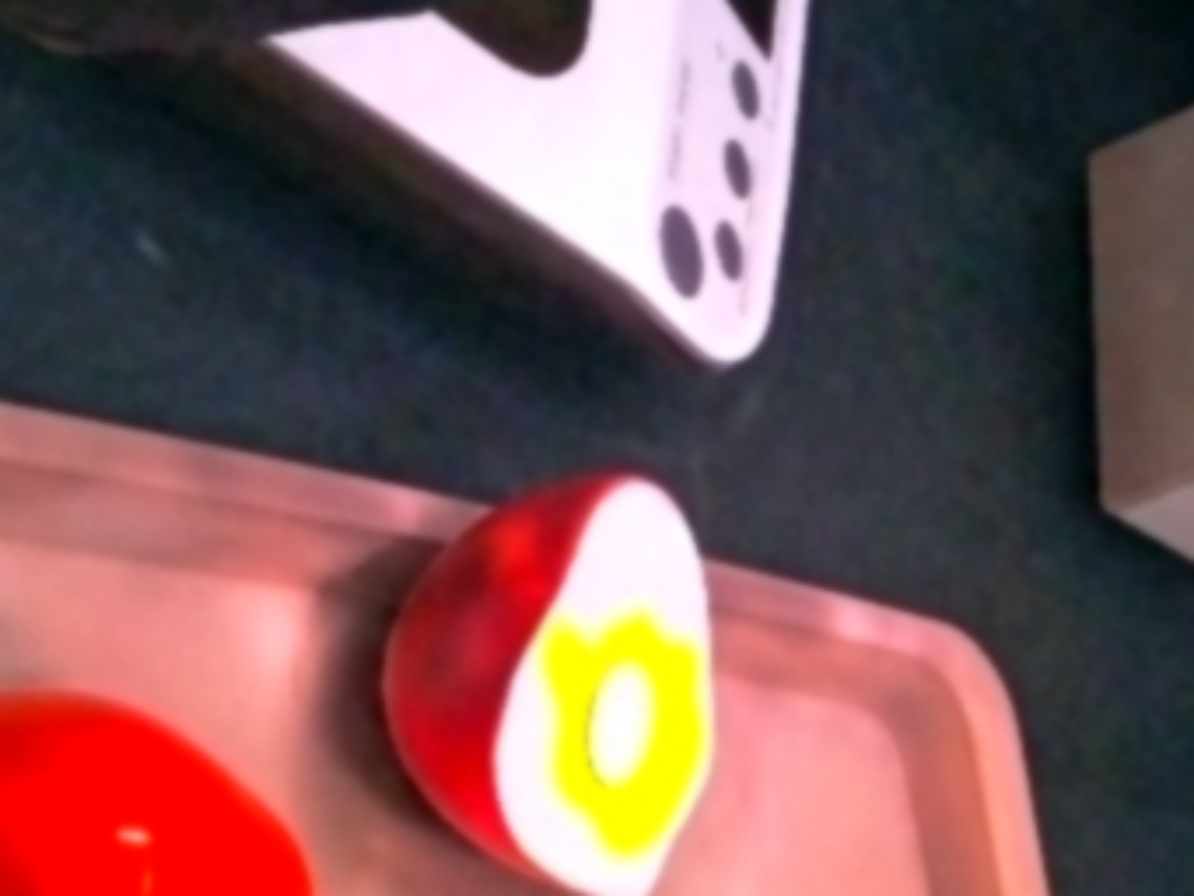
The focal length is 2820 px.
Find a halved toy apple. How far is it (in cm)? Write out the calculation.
Pixel: (572, 757)
Endpoints: (549, 486), (549, 882)
Apparent size = 882 − 486 = 396 px
Physical size ≈ 5.0 cm
Distance from the camera = focal length × physical size / apparent size = 2820 × 5.0 / 396 = 35.6 cm
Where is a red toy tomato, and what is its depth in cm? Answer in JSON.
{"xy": [5, 890], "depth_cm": 29.5}
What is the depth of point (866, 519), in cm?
46.3
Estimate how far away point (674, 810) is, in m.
0.38
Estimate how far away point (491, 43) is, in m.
0.37
